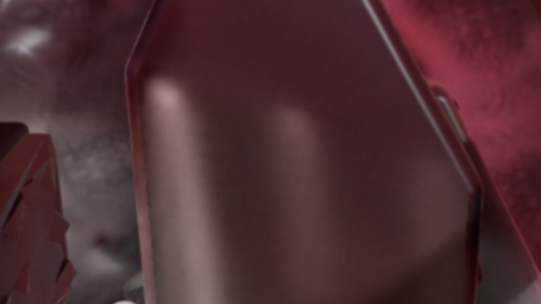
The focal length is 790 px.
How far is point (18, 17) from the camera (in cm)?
10.2
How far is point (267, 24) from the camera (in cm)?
6.8
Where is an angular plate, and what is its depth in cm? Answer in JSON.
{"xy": [252, 194], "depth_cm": 7.2}
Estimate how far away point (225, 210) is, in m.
0.072
